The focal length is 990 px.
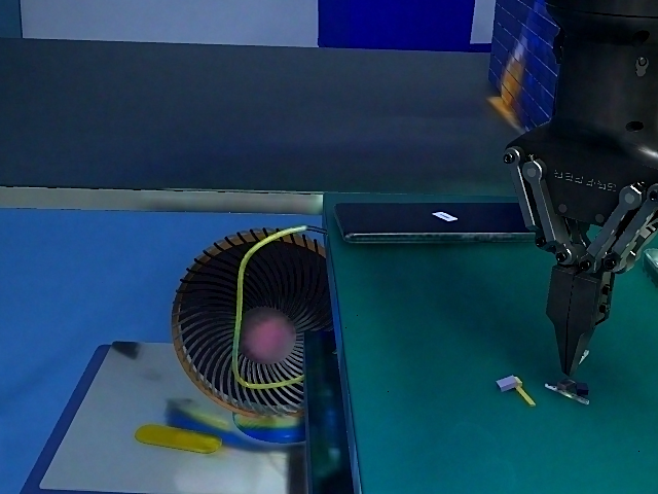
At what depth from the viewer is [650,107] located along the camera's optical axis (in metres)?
0.451

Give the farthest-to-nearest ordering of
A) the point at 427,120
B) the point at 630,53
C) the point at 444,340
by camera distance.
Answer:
the point at 427,120, the point at 444,340, the point at 630,53

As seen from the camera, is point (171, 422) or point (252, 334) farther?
point (171, 422)

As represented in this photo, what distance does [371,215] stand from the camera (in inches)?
30.74

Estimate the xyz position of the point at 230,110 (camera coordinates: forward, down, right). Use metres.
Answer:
(1.150, -0.158, -0.114)

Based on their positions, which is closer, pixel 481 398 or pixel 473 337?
pixel 481 398

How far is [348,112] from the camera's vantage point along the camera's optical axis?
3.813ft

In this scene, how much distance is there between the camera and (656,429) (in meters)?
0.507

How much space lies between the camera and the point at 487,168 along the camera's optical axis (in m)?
0.959

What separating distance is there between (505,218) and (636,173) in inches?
12.95

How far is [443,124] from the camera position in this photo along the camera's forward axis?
112.6cm

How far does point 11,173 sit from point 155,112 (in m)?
0.271

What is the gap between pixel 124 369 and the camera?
1.308 m

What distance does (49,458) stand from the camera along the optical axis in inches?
43.77

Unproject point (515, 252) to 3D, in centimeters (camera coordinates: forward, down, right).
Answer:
(74.2, 0.4, 14.0)

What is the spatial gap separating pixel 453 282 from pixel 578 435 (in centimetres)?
20.1
